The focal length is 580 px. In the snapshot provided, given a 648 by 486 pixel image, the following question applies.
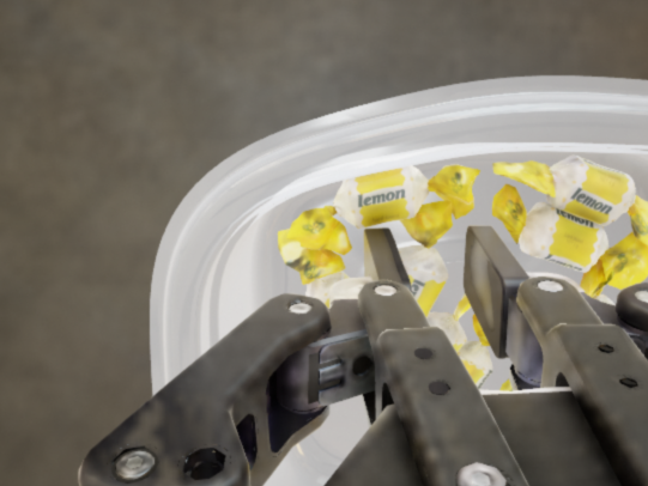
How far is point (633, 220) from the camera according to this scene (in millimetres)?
170

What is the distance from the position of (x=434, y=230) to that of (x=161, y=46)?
0.10 meters

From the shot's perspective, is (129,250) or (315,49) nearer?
(315,49)

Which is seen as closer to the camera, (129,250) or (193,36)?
(193,36)

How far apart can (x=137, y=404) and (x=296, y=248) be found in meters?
0.09

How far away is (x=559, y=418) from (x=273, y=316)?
2.10 inches

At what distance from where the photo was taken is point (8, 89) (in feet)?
0.54

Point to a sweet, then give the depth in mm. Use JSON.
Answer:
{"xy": [557, 225], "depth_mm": 169}

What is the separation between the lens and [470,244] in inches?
6.46

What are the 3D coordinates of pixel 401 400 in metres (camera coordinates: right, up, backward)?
(0.012, -0.023, -0.087)

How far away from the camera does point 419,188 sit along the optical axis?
16.6 centimetres

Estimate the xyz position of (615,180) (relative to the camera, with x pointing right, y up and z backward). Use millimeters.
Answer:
(82, 18, -164)

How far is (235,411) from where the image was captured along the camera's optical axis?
0.10m

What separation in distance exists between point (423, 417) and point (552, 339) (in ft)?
0.12

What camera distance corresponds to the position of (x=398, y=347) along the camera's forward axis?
9.7 centimetres

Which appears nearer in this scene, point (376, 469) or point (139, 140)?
point (376, 469)

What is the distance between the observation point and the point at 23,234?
183mm

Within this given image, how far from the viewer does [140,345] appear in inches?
7.86
